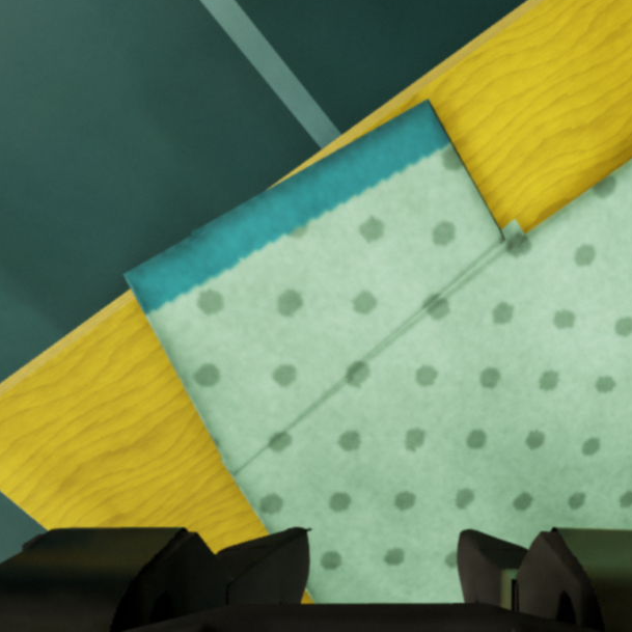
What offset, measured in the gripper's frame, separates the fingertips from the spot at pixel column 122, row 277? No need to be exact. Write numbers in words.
Left by twelve centimetres; up by eight centimetres; forward by thirteen centimetres
